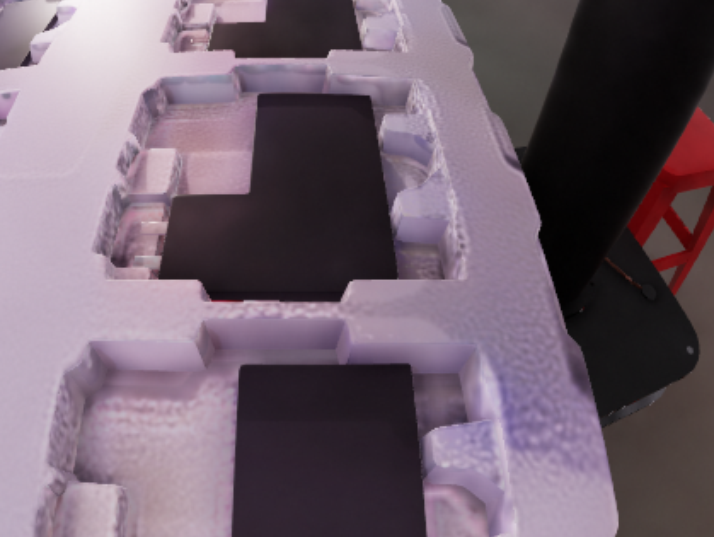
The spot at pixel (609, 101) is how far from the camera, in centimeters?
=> 47 cm
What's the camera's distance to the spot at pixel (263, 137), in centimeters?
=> 16 cm
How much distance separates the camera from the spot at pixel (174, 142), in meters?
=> 0.16 m
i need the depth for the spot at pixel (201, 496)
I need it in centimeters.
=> 10 cm
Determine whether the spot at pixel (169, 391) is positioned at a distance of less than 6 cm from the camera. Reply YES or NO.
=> NO
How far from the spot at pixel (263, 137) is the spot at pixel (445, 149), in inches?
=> 2 in
